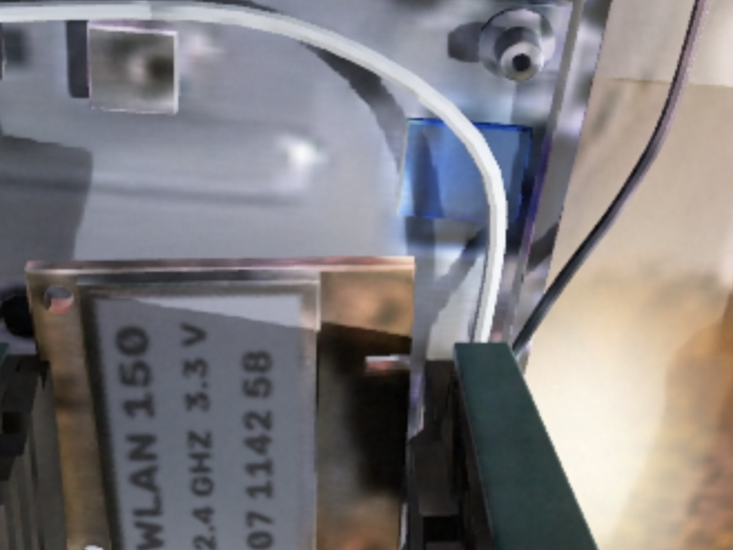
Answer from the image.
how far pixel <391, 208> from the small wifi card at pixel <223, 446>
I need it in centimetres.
3.2 centimetres
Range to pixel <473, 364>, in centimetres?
9.8 centimetres
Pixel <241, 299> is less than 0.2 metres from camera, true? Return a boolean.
true
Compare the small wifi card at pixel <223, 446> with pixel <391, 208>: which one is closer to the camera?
the small wifi card at pixel <223, 446>
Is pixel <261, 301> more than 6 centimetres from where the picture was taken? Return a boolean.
true
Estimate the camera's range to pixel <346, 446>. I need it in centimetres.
10.5 centimetres
